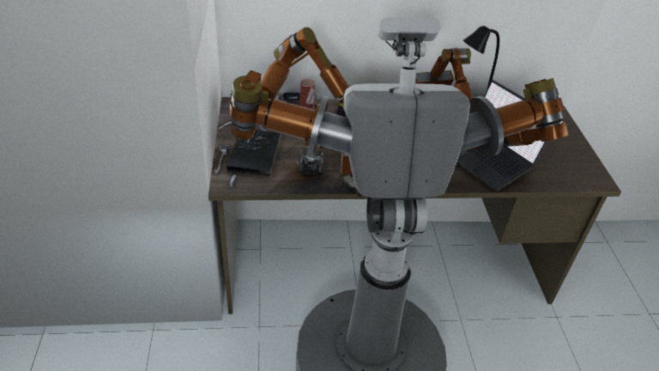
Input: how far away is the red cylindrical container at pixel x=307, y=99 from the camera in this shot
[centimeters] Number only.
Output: 240
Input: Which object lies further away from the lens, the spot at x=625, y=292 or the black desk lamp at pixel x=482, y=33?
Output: spot at x=625, y=292
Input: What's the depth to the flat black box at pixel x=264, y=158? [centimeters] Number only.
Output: 215
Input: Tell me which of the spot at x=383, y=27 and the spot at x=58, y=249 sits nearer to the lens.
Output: spot at x=383, y=27
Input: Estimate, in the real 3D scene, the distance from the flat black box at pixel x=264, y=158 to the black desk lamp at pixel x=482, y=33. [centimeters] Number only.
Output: 93
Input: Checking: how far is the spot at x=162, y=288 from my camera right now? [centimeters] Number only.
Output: 235
